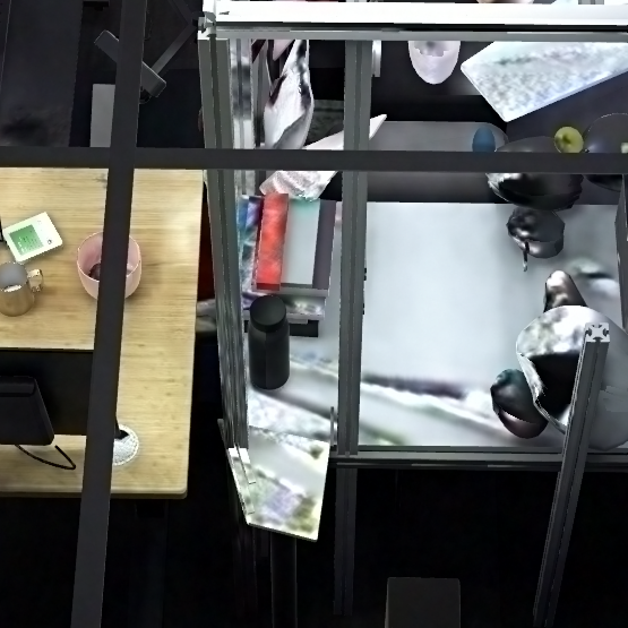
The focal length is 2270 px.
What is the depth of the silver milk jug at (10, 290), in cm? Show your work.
Physical size: about 10.2 cm
Endpoints: (0, 311), (24, 267)
Apparent size = sqrt((24 - 0)^2 + (311 - 267)^2) = 50 px
Distance = focal length * physical size / apparent size = 2270 * 10.2 / 50 = 463.1 cm
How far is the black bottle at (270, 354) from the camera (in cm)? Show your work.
Physical size: about 7.7 cm
Endpoints: (249, 354), (289, 354)
Apparent size = 289 - 249 = 40 px
Distance = focal length * physical size / apparent size = 2270 * 7.7 / 40 = 437.0 cm
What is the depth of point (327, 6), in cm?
332.2
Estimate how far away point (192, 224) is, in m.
4.565
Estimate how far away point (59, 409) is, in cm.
406.9
